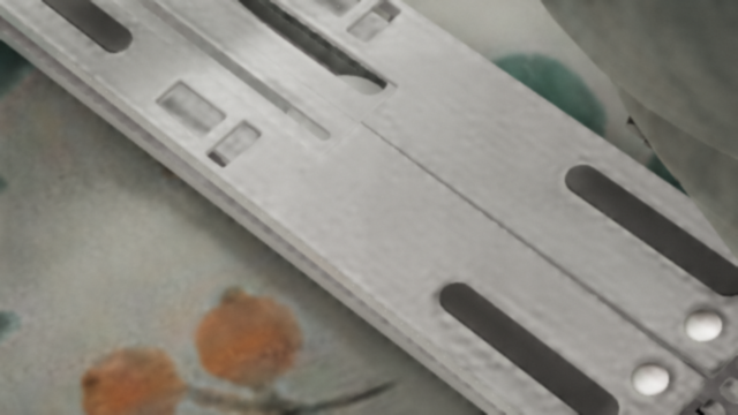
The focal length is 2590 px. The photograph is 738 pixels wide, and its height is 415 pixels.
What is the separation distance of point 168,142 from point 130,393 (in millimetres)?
57

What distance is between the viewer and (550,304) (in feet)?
1.723

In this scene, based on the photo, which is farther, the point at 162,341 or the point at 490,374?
the point at 162,341

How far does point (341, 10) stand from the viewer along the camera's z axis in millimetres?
578

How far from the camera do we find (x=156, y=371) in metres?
0.547

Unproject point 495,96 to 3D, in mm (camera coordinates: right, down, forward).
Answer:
(27, -24, 557)

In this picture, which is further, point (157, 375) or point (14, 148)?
point (14, 148)

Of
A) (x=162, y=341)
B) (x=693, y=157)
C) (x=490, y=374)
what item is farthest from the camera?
(x=162, y=341)

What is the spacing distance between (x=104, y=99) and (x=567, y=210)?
113 mm

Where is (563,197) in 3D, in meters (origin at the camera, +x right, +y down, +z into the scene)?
(0.040, -0.002, 0.540)

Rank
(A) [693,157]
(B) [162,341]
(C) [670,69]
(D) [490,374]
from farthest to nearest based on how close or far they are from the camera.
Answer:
(B) [162,341] → (D) [490,374] → (A) [693,157] → (C) [670,69]

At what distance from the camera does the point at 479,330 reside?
0.523m

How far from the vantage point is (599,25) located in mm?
198

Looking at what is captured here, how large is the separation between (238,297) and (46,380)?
4.4cm

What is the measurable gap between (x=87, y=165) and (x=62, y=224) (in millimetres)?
16

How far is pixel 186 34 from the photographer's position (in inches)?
22.96

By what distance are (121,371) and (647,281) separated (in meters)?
0.113

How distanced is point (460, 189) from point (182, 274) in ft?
0.212

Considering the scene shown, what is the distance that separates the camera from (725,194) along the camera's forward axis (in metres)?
0.254

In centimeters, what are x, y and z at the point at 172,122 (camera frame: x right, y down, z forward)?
(-4.3, -1.8, 56.2)

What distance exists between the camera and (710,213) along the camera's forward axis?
10.53 inches

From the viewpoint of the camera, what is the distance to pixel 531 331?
522mm
